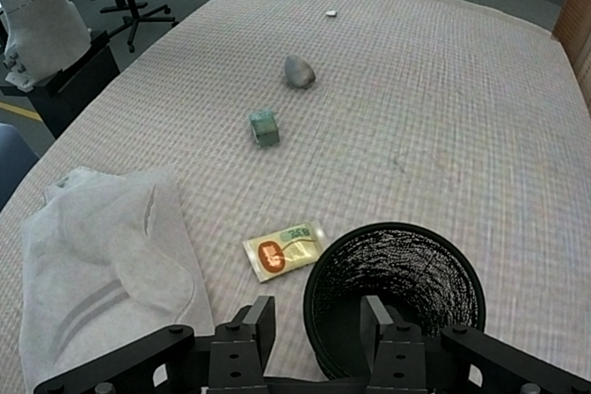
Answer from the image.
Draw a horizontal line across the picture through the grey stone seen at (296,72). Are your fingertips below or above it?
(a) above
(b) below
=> b
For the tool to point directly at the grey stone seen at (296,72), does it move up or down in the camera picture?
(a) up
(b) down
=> a
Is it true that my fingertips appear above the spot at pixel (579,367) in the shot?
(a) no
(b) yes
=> b
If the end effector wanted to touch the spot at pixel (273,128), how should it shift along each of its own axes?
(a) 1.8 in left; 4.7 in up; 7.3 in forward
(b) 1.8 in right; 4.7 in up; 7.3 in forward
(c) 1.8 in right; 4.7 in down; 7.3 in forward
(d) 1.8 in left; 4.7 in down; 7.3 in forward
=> a
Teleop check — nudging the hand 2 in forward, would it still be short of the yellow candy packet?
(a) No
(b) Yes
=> b
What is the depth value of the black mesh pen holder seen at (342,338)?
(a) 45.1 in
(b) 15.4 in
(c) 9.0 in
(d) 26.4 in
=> c
